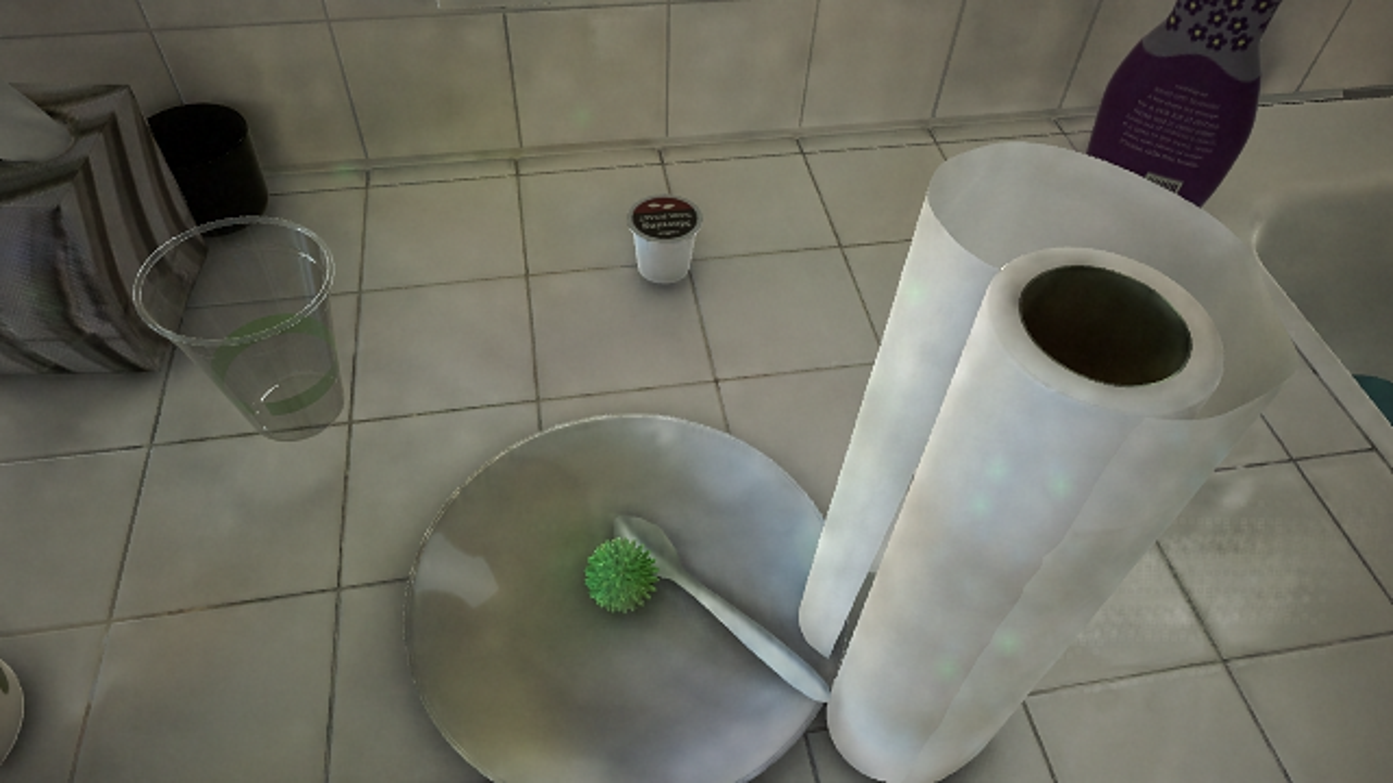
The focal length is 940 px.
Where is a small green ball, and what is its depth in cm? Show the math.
Position in the image: (625, 564)
Edge pixels: (622, 539), (622, 612)
Span in pixels = 612 - 539 = 73 px
Real span ≈ 3.7 cm
Depth = focal length · real span / span in pixels = 940 · 3.7 / 73 = 47.6 cm
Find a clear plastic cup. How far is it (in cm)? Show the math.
Position in the image: (210, 301)
Edge pixels: (205, 376), (329, 250)
Span in pixels = √((329 - 205)² + (376 - 250)²) = 177 px
Real span ≈ 9.1 cm
Depth = focal length · real span / span in pixels = 940 · 9.1 / 177 = 48.3 cm
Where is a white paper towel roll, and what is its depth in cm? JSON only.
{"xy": [982, 405], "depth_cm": 24.7}
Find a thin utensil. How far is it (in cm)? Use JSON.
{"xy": [804, 684], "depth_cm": 43.4}
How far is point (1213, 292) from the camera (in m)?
0.277
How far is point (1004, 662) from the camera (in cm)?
32.7
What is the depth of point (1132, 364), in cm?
26.3
